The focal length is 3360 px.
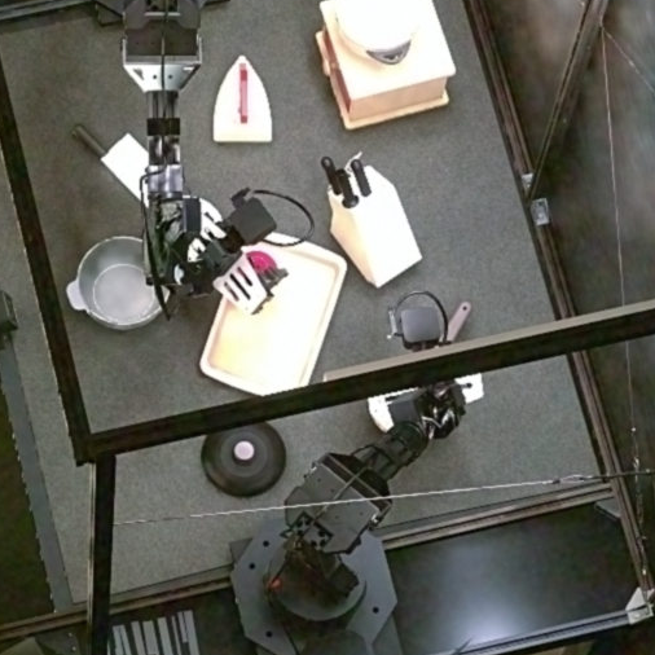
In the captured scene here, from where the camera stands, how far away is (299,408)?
10.281 ft

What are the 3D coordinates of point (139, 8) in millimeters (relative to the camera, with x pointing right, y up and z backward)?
(-239, 406, -4270)

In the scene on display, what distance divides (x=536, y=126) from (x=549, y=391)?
1.174 ft

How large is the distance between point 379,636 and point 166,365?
0.470m

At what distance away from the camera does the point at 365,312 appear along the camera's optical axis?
4.540m

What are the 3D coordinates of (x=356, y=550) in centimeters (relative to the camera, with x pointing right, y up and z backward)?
(3.7, -28.7, -432.0)

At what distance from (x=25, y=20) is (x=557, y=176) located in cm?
78.1

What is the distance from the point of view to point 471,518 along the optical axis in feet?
14.544

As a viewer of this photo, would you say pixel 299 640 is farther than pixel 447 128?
No

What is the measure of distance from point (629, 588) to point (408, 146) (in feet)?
2.249

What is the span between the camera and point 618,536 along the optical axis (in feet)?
14.631

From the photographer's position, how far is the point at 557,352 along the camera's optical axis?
3.181 meters

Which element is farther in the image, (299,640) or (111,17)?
(111,17)

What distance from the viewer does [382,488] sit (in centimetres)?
400.9

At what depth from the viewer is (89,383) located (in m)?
4.483

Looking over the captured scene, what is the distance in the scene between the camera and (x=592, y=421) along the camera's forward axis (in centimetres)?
448.8
